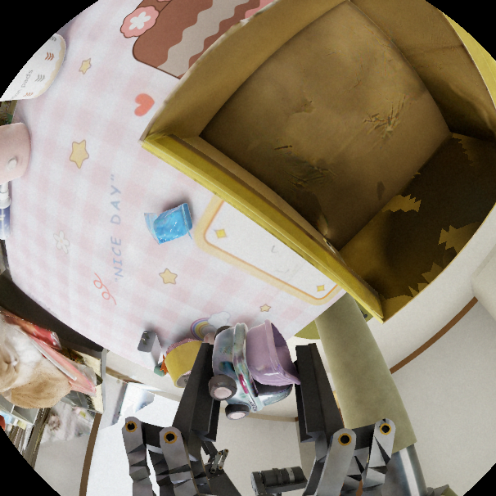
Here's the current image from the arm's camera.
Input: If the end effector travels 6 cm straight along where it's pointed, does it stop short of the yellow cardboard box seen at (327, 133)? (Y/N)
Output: Y
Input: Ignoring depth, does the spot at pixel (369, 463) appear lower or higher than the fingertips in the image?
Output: In the image, the spot at pixel (369, 463) appears lower than the fingertips.
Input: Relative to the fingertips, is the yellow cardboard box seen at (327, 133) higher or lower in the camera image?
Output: The yellow cardboard box seen at (327, 133) is higher in the camera image.
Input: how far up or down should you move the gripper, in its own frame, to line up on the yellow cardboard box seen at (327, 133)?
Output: Move 13.7 cm up.
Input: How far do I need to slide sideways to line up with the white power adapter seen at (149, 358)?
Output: From here, 18.5 cm to the left.
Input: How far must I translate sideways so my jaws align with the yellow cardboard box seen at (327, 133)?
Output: 6.6 cm to the right or so.
